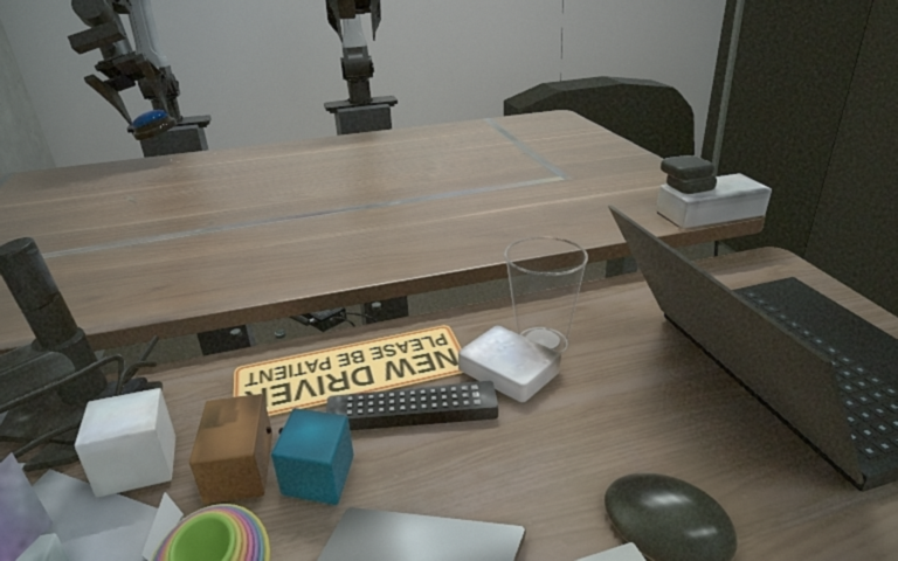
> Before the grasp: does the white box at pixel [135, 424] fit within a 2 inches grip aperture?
no
